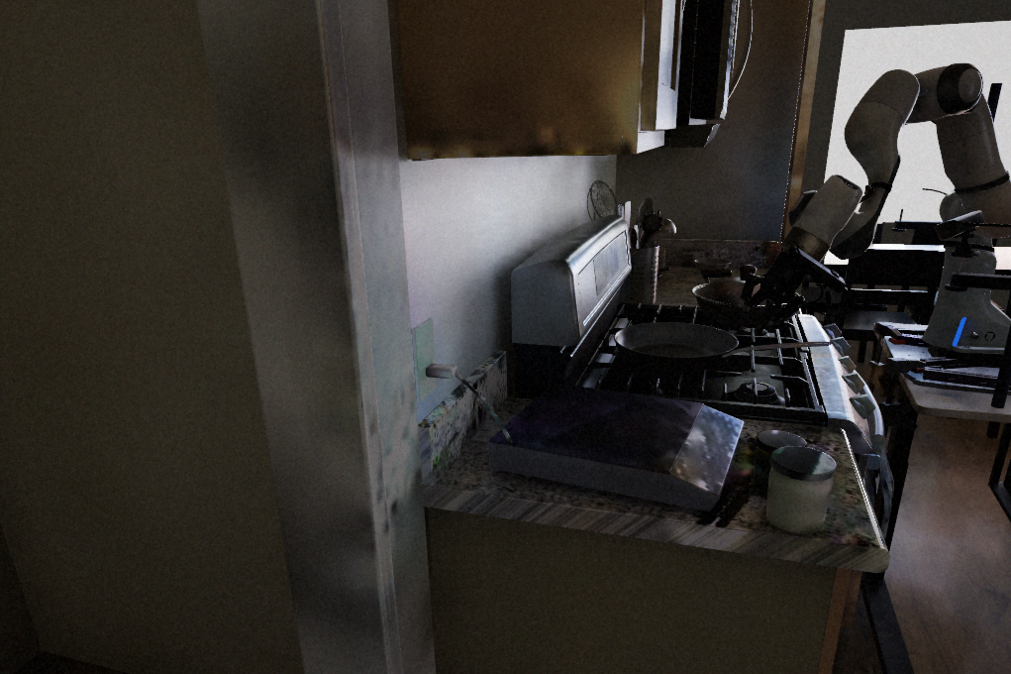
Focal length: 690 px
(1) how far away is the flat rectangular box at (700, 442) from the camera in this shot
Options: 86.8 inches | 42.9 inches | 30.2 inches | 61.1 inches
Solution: 42.9 inches
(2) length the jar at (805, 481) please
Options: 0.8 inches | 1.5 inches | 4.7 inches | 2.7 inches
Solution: 4.7 inches
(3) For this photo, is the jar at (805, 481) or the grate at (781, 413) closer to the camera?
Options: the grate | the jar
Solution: the jar
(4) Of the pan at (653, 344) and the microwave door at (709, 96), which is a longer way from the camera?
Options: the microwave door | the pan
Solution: the pan
